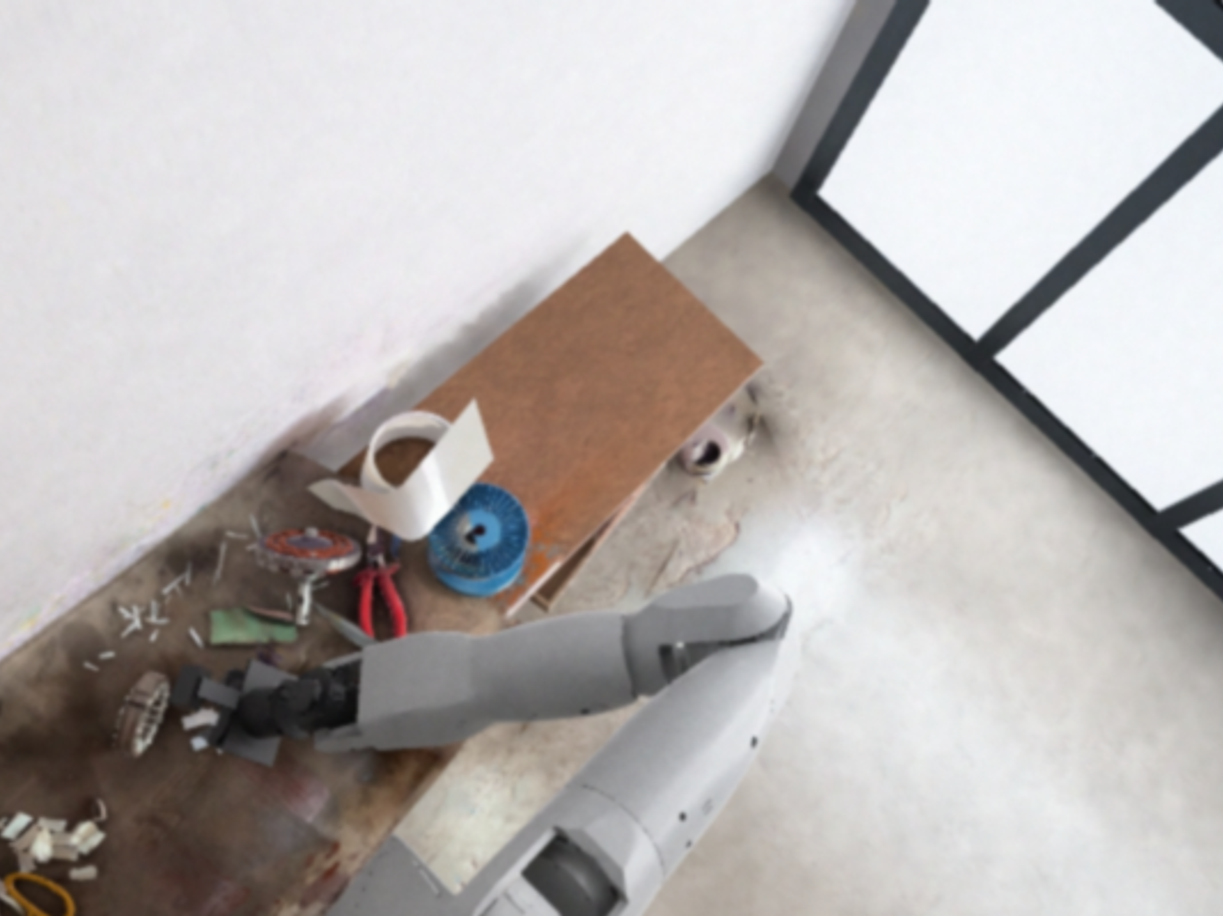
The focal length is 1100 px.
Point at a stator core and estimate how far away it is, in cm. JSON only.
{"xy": [154, 692], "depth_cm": 125.3}
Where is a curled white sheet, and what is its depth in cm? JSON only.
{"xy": [450, 455], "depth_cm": 140.0}
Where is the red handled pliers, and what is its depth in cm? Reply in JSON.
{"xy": [368, 575], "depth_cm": 142.0}
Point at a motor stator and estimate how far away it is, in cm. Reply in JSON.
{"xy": [326, 547], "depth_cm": 136.5}
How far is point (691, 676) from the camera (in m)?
1.004
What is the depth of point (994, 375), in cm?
228.0
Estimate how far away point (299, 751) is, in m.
1.342
